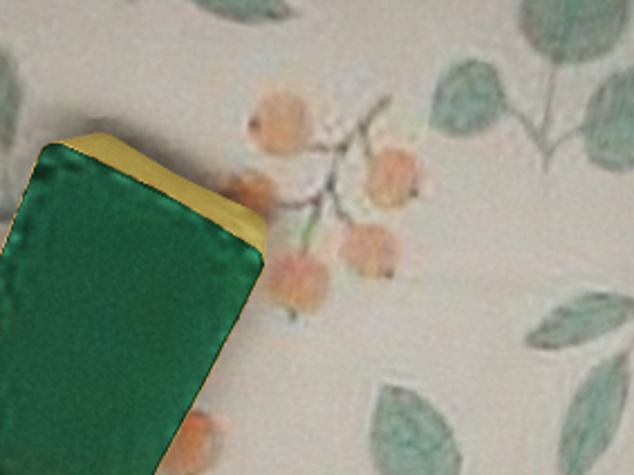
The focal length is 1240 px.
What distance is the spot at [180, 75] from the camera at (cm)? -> 34.9
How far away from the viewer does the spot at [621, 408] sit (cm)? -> 36.9
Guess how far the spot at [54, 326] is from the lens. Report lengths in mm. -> 339
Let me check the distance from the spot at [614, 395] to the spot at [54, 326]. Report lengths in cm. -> 16.4
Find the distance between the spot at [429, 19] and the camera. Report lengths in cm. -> 34.1
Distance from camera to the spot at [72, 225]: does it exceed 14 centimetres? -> yep
